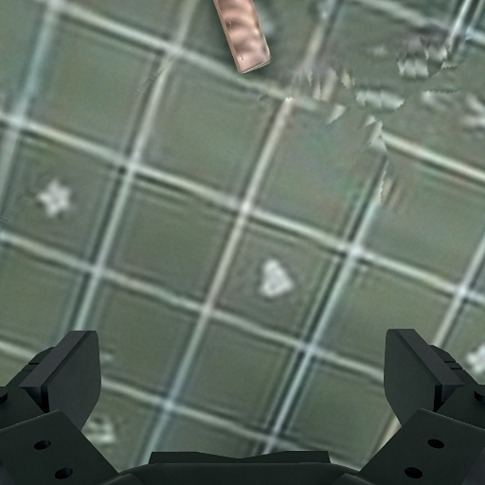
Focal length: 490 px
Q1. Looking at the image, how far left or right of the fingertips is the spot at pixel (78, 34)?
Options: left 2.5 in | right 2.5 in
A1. left 2.5 in

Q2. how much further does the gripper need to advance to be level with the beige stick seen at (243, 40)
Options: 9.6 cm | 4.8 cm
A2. 4.8 cm

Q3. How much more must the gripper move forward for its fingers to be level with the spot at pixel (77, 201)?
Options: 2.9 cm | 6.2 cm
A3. 6.2 cm

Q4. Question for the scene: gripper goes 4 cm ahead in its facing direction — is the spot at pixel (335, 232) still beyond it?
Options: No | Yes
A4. Yes

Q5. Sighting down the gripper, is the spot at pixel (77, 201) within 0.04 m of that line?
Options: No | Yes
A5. No

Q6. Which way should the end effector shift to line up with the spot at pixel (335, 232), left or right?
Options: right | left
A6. right

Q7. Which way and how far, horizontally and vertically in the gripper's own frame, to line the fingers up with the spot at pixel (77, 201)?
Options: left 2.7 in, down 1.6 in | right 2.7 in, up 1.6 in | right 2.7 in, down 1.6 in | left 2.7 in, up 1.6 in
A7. left 2.7 in, up 1.6 in

